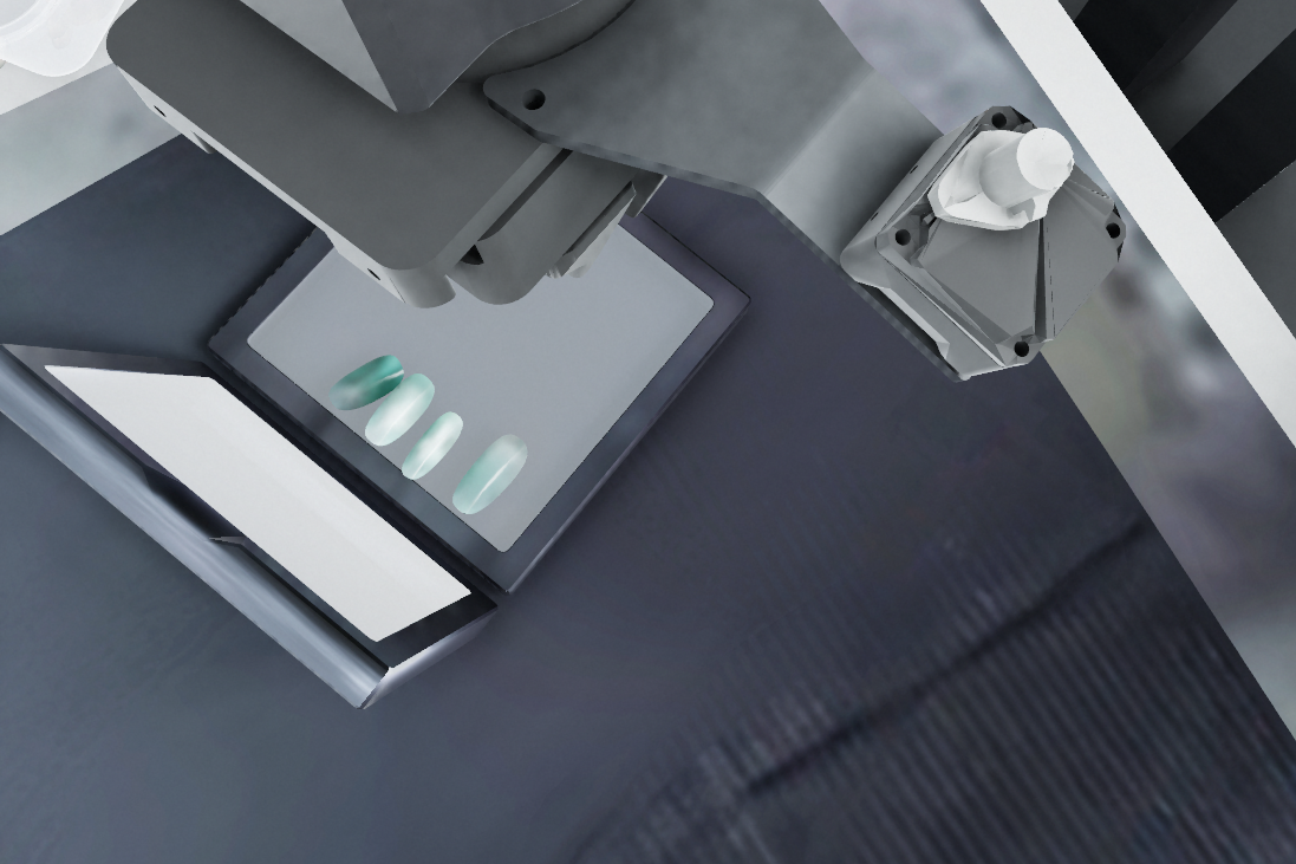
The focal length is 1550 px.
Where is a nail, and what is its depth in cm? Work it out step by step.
Location: (401, 417)
Endpoints: (369, 440), (429, 380)
Span in pixels = sqrt((429 - 369)^2 + (440 - 380)^2) = 85 px
True span: about 1.9 cm
Distance = focal length * true span / span in pixels = 1550 * 1.9 / 85 = 34.6 cm
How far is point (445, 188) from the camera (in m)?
0.215
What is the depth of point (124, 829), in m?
0.337
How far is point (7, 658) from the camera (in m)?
0.343
